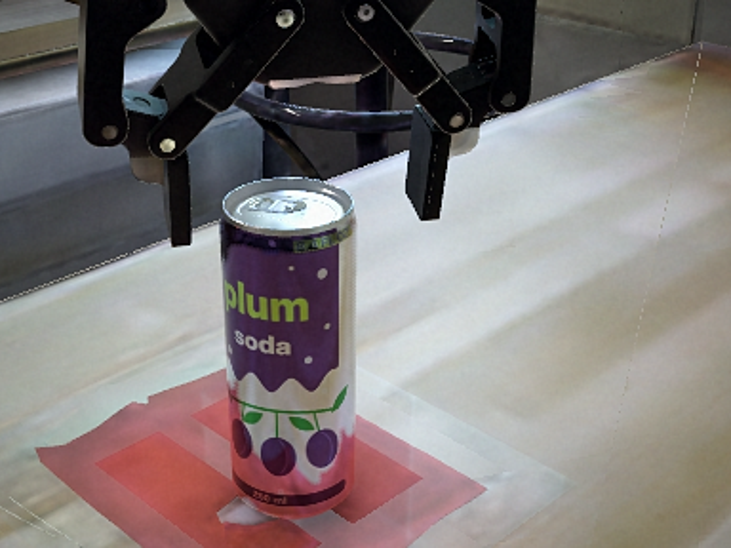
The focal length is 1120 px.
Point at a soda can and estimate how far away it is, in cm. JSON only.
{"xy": [267, 221], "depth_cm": 41.7}
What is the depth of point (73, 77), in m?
1.283
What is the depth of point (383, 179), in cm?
81.1
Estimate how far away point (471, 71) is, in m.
0.388
